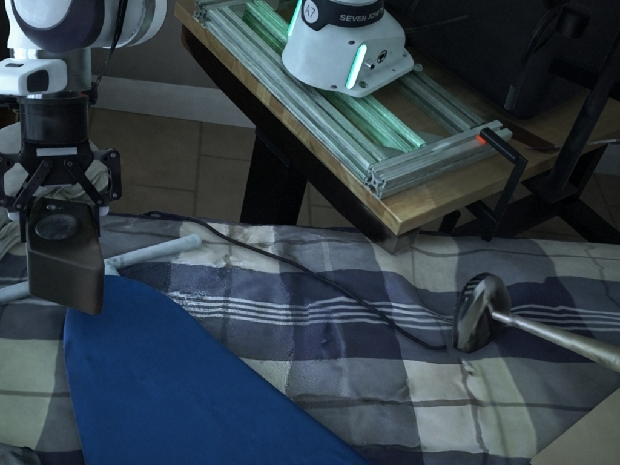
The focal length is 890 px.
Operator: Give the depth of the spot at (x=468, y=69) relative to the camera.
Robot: 5.0 feet.
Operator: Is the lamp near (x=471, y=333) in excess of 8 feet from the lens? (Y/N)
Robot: N.
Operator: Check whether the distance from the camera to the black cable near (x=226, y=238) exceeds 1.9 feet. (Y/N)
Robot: Y.
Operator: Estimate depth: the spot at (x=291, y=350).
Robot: 3.8 feet.
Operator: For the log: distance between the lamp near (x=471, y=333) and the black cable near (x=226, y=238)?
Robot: 1.3 feet.
